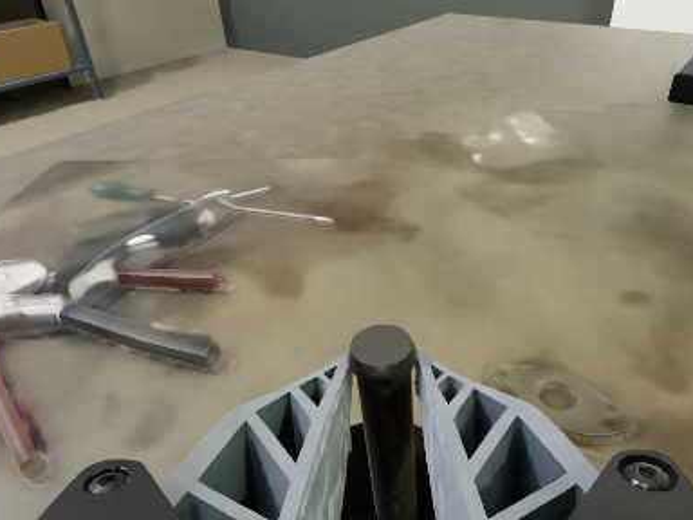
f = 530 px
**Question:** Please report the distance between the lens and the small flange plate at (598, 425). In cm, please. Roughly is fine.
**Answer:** 29 cm

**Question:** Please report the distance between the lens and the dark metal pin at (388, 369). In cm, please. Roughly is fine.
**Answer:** 10 cm

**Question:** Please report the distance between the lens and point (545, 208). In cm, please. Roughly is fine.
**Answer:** 50 cm

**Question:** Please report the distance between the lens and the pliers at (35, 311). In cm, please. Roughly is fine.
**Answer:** 38 cm

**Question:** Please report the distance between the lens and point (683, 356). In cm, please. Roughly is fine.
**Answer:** 33 cm

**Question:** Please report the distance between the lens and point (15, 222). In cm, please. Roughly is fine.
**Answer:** 54 cm

